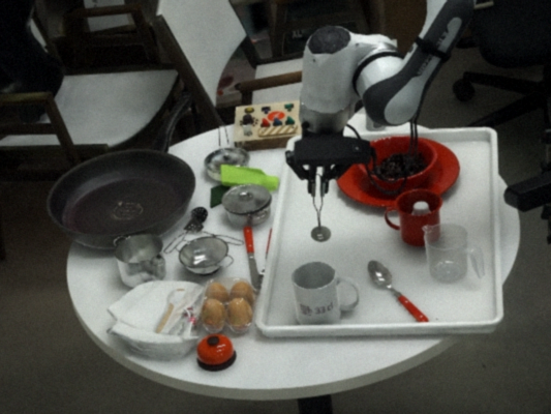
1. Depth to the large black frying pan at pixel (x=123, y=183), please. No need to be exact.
3.0 meters
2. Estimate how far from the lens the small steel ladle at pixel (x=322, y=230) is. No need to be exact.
2.5 meters
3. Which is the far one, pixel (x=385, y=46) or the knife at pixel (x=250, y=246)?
the knife at pixel (x=250, y=246)
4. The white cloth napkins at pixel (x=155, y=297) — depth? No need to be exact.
2.6 meters
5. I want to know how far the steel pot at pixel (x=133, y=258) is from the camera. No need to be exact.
2.7 meters
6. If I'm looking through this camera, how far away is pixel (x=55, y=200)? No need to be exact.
2.9 meters
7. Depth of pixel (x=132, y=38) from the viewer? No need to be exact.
4.0 meters
